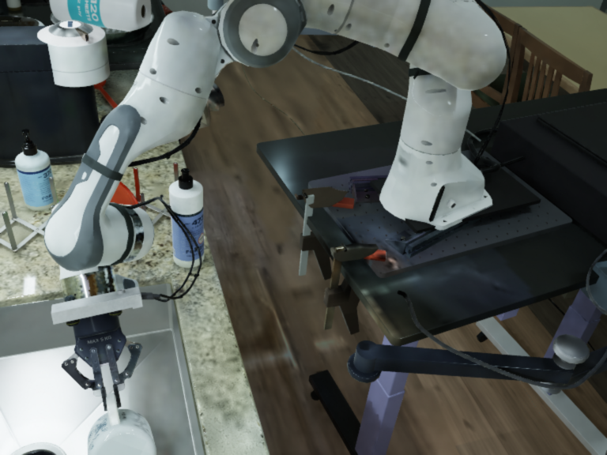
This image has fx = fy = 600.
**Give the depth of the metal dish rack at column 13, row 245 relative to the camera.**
approx. 1.18 m

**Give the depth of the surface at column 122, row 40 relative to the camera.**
approx. 1.85 m

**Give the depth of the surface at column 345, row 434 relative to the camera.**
approx. 1.82 m

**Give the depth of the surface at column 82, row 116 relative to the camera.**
approx. 1.40 m

